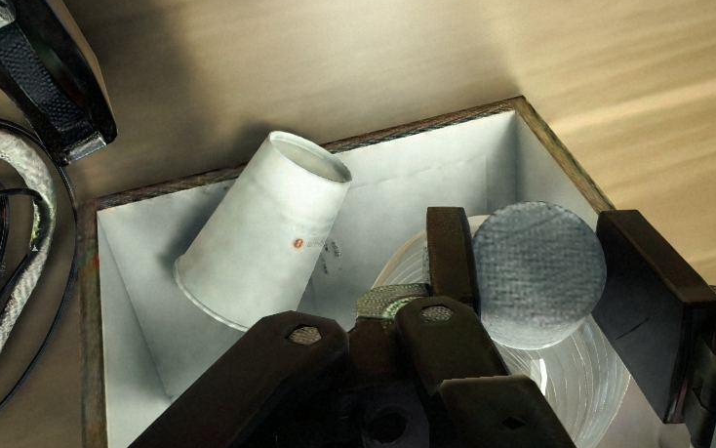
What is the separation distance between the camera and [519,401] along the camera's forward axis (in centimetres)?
10.0

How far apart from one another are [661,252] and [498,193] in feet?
1.670

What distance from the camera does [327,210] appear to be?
21.56 inches

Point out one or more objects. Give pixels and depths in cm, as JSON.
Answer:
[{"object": "white paper cup", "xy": [304, 200], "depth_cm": 53.6}]

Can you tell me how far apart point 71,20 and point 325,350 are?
17.21 inches

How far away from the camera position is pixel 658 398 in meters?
0.142

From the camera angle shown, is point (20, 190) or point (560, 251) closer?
point (560, 251)

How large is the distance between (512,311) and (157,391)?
525 millimetres

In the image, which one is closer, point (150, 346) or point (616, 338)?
point (616, 338)

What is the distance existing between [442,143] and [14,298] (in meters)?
0.308

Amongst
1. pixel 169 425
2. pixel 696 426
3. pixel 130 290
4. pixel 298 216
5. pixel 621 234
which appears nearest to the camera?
pixel 169 425

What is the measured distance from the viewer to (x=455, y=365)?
4.43 inches

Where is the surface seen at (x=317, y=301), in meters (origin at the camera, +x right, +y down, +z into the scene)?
(-0.030, 0.058, 0.670)

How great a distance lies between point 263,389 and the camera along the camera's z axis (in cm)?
10.8

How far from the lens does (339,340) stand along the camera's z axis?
0.118 metres

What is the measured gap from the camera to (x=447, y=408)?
0.100 metres

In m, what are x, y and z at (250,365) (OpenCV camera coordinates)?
(-0.014, 0.018, 0.113)

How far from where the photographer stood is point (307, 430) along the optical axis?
0.395 ft
